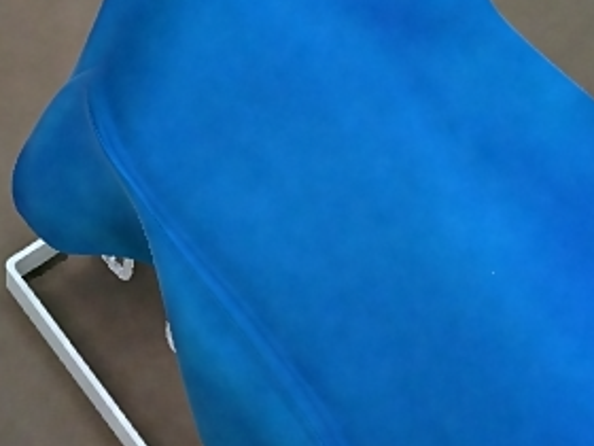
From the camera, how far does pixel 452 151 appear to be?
0.692 metres

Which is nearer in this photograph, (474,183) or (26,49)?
(474,183)

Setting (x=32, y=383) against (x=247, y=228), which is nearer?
(x=247, y=228)

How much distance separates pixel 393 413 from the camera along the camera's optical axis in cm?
67.6

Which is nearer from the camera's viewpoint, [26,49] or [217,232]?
[217,232]

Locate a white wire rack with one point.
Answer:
[98, 396]

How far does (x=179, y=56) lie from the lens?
702 mm

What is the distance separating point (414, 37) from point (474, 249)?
0.216ft

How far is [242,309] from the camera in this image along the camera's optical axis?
0.682m

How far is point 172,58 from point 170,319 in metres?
0.069

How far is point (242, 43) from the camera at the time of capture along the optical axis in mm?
699

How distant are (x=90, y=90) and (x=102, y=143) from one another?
0.023 metres

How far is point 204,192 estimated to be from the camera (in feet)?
2.277

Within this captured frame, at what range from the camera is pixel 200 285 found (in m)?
0.682

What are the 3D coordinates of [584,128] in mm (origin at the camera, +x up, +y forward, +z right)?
(25, 713, 77)

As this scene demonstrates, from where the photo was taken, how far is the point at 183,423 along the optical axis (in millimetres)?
841

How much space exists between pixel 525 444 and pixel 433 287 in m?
0.047

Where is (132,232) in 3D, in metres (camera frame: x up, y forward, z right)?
(-0.003, 0.729, -0.045)
